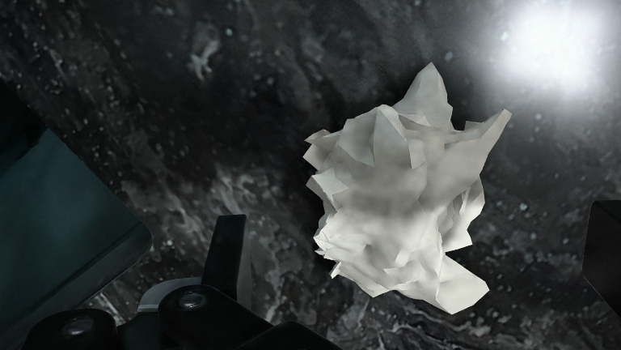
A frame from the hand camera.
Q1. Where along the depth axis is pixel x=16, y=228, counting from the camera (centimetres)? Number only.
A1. 49.5

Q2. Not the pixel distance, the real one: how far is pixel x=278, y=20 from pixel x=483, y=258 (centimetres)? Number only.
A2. 11.0

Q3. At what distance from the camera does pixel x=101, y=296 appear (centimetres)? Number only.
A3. 22.2

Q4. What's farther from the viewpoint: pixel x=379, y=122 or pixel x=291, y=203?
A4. pixel x=291, y=203

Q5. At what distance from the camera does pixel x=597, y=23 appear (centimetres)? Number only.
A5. 19.4

